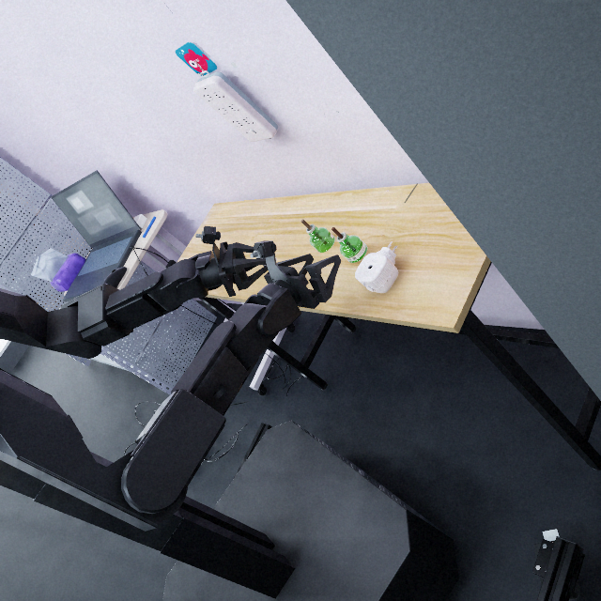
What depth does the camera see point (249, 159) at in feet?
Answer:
The range from the camera to point (249, 159) is 4.8 ft.
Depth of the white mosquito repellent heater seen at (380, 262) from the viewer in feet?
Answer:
Measured from the camera, the white mosquito repellent heater seen at (380, 262) is 3.4 ft away.
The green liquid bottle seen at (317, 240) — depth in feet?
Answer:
The estimated depth of the green liquid bottle seen at (317, 240) from the camera is 4.0 ft.
